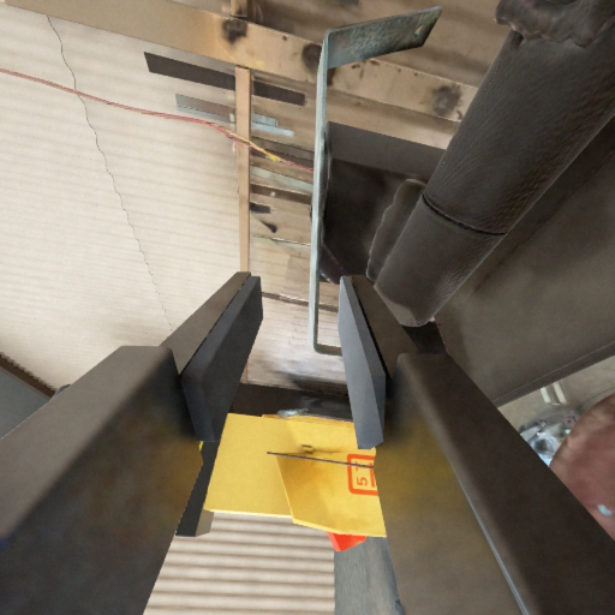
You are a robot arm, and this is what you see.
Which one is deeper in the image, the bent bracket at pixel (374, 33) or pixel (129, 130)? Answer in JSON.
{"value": "pixel (129, 130)"}

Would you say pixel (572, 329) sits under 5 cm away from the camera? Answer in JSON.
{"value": false}

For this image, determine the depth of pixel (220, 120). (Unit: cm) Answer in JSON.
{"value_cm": 69.9}

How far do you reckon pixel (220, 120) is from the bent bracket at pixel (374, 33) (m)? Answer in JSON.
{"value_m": 0.760}

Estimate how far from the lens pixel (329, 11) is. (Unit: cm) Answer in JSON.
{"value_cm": 54.3}

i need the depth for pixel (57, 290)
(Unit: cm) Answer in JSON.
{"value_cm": 127.9}

